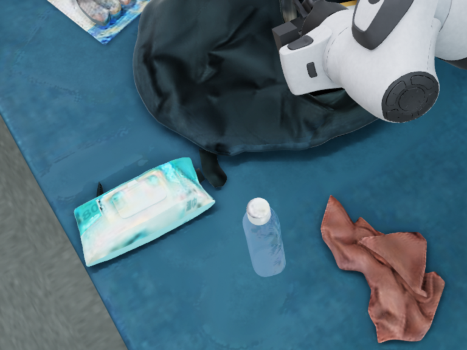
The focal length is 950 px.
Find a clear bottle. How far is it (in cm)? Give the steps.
Location: (256, 236)
Opposite edges: (248, 245), (282, 239)
Apparent size = sqrt((282 - 248)^2 + (245 - 239)^2) = 35 px
Physical size ≈ 4.7 cm
Distance = focal length * physical size / apparent size = 950 * 4.7 / 35 = 127.6 cm
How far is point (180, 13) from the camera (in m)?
1.536
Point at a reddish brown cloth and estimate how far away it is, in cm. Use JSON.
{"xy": [376, 253], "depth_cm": 138.4}
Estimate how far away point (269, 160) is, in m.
1.483
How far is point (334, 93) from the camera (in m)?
1.457
